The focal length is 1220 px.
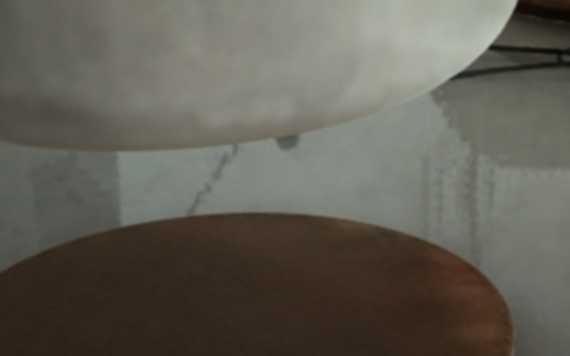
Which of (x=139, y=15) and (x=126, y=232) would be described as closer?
(x=139, y=15)

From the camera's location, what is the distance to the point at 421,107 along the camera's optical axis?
0.66m

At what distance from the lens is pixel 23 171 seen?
577 millimetres

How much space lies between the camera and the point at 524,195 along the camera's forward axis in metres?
0.53

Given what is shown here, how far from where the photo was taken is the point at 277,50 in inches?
10.25

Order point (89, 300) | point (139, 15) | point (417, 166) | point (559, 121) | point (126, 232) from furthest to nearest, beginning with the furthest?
1. point (559, 121)
2. point (417, 166)
3. point (126, 232)
4. point (89, 300)
5. point (139, 15)

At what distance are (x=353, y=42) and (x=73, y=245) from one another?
22.1cm

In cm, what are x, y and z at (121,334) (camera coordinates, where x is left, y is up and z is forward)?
(5.1, -4.9, 38.9)

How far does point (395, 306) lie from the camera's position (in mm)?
400

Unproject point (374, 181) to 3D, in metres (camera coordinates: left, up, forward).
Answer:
(-0.040, -0.001, 0.549)

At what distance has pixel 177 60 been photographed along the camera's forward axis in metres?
0.26

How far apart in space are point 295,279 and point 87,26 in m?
0.19

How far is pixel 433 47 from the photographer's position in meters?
0.28

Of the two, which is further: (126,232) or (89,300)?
(126,232)

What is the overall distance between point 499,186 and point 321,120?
0.27 meters

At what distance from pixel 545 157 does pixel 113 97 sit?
0.35m

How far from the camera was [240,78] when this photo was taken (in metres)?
0.26

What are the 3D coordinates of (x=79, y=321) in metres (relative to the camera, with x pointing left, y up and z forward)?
(0.066, -0.046, 0.398)

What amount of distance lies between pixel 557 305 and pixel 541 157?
16.2cm

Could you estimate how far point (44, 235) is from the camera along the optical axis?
500 millimetres

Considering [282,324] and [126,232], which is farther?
[126,232]

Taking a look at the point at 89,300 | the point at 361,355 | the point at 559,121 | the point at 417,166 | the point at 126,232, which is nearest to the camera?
the point at 361,355

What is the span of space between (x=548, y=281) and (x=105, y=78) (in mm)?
235
